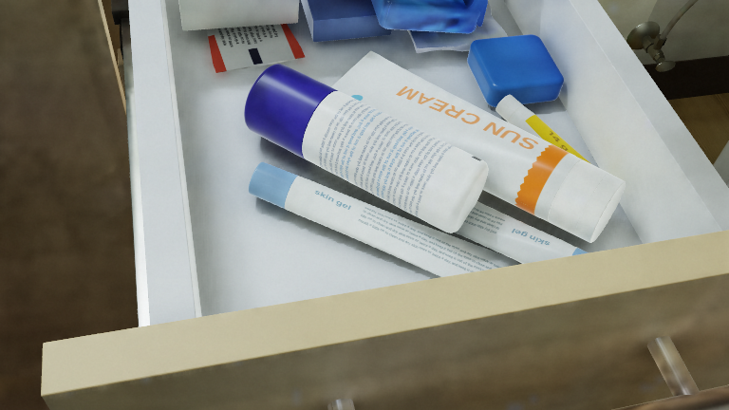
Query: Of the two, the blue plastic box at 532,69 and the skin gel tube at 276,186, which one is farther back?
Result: The blue plastic box.
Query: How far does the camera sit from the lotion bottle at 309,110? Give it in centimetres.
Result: 34.6 cm.
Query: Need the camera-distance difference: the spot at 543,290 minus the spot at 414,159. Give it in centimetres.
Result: -9.2 cm.
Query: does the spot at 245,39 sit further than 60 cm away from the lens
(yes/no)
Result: No.
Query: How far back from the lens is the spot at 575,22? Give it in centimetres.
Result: 39.1 cm.
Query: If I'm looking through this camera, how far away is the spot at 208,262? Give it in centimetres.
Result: 33.2 cm.
